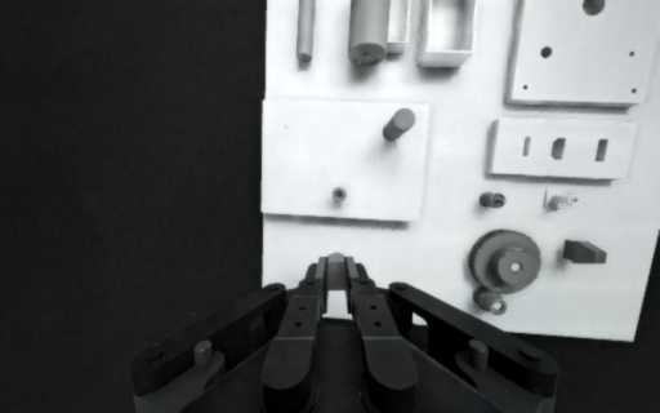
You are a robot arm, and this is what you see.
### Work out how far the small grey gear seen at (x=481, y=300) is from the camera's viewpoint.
19.9 cm

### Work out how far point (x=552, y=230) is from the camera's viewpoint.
19.9 cm

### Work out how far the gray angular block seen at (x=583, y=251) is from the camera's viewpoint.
18.3 cm

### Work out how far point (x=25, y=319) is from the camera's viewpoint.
24.6 cm

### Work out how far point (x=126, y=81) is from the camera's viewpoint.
21.0 cm

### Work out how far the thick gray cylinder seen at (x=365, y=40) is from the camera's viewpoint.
15.9 cm

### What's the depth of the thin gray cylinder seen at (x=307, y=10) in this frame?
17.6 cm

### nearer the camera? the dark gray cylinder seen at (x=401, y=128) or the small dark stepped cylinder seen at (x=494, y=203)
The dark gray cylinder

